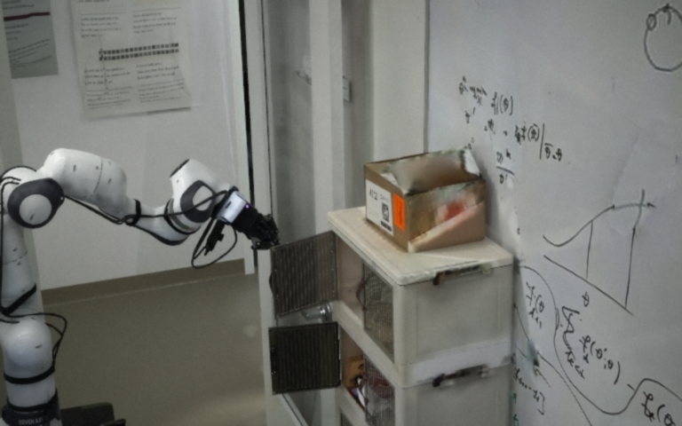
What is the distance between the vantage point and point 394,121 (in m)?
3.05

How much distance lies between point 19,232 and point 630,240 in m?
1.32

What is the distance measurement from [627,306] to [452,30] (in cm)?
89.7

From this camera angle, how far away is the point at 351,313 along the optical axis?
269.0 centimetres

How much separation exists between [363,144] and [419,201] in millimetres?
952

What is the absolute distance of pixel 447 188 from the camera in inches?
95.43

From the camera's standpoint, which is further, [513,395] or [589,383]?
[513,395]

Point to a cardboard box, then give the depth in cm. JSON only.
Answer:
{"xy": [447, 181], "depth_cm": 243.4}

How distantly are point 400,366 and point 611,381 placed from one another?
19.89 inches

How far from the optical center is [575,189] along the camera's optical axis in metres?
2.13

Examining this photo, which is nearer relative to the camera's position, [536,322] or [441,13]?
[536,322]

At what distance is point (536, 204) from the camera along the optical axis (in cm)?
229.8

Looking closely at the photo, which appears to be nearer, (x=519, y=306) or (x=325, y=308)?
(x=519, y=306)

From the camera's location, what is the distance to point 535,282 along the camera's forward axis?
235.2 cm

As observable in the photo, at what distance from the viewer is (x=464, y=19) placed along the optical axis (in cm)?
250.2

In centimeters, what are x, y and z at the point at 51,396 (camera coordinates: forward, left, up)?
(244.7, 68.9, -43.7)

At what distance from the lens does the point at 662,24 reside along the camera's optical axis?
1791mm

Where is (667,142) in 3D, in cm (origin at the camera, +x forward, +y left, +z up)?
(182.6, -58.1, 12.6)
